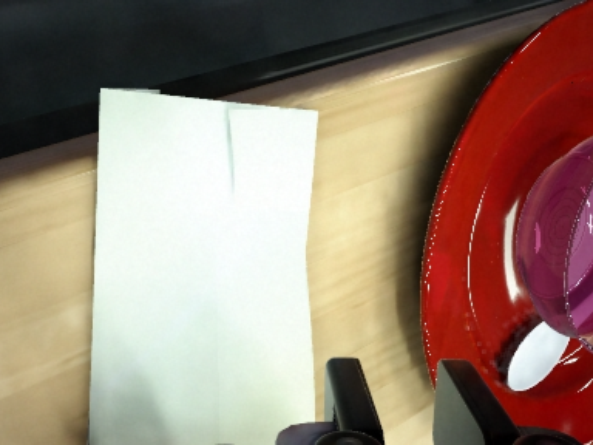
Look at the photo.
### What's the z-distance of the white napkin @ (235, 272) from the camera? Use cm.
28.7 centimeters

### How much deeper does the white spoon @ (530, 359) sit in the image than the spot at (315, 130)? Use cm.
11.0 centimeters

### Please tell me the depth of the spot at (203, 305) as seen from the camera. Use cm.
28.0 centimeters

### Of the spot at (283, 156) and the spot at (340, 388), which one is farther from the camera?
the spot at (283, 156)

